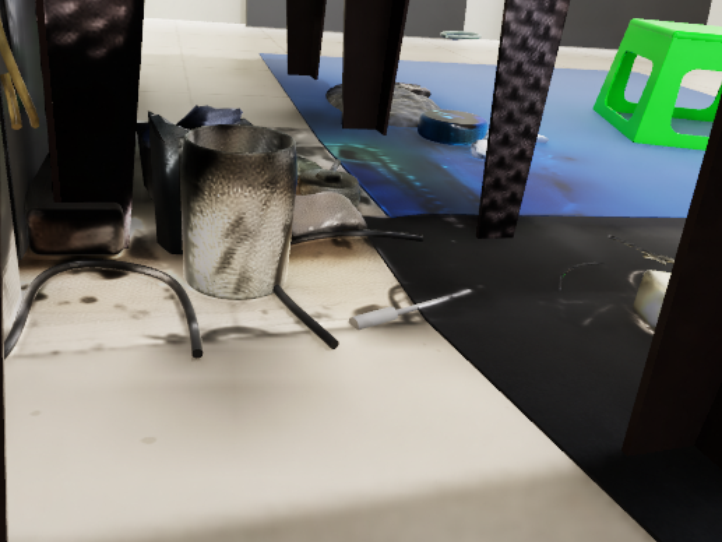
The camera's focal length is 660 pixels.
Question: Q: distance between the blue lid at pixel (468, 132) and the light grey rod at pixel (379, 317)?
[A] 62.0 cm
[B] 124.1 cm
Answer: [A] 62.0 cm

Question: Depth check: is the light grey rod at pixel (379, 317) in front of the green stool at pixel (648, 125) from the camera's point of view?
[A] Yes
[B] No
Answer: [A] Yes

Question: Check if the blue lid at pixel (468, 132) is closer to camera than the mottled cylindrical container at pixel (249, 193).
[A] No
[B] Yes
Answer: [A] No

Question: What is the depth value of point (256, 59)?
[A] 410.1 cm
[B] 173.8 cm
[C] 629.8 cm
[D] 267.0 cm
Answer: [B] 173.8 cm

